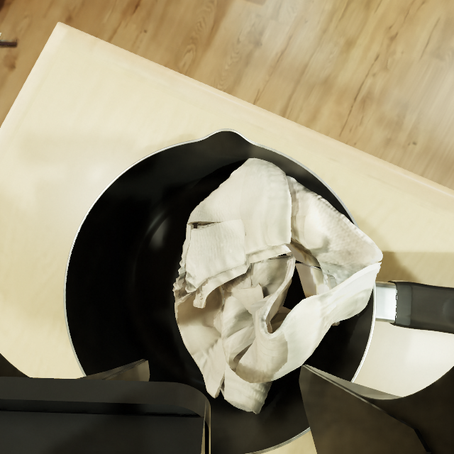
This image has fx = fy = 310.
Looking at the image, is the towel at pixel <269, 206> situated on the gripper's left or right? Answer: right
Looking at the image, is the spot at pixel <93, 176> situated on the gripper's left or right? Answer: left
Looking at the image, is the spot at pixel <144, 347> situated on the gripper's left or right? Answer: left
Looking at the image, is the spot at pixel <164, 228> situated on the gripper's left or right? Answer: left
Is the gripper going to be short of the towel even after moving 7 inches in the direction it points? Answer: No
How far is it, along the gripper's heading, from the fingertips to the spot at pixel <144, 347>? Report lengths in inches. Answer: 3.8
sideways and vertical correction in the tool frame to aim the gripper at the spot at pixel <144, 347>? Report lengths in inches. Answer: 3.0 left, 3.6 down
